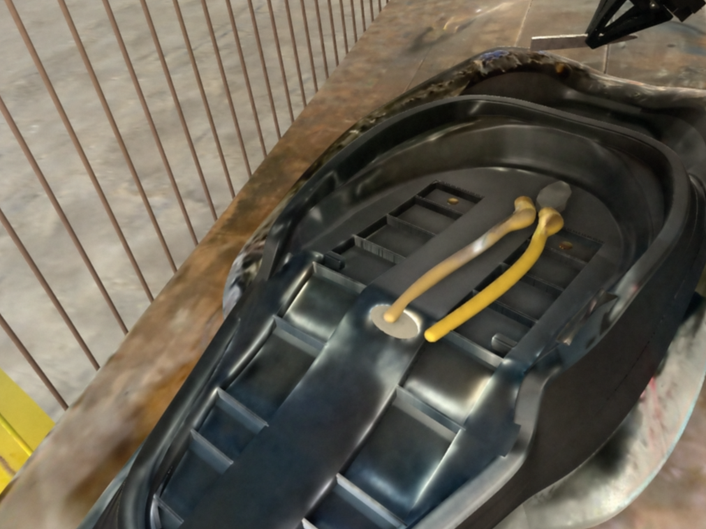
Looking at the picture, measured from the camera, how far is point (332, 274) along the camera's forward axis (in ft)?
1.761

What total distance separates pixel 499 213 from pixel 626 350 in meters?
0.212

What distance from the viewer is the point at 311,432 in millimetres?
467

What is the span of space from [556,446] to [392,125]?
376mm

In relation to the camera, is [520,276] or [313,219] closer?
[520,276]

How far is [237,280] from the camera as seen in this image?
2.068 feet

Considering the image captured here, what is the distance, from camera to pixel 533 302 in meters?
0.525

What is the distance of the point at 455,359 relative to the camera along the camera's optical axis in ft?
1.549

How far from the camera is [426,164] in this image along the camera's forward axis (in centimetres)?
69.0

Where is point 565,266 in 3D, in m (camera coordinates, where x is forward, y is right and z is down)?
(0.571, 0.199, 0.002)

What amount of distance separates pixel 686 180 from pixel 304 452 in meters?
0.420

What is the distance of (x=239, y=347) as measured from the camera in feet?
1.729

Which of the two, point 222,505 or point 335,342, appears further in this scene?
point 335,342

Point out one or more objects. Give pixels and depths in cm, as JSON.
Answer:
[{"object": "thin flat strip", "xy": [563, 43], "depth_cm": 67.1}, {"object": "pliers", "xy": [548, 213], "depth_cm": 59.0}]

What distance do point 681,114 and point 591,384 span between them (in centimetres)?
42.4

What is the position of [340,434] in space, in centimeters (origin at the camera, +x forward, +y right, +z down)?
(46.1, -0.9, 12.8)

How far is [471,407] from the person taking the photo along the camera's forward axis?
1.486ft

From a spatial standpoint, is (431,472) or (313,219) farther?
(313,219)
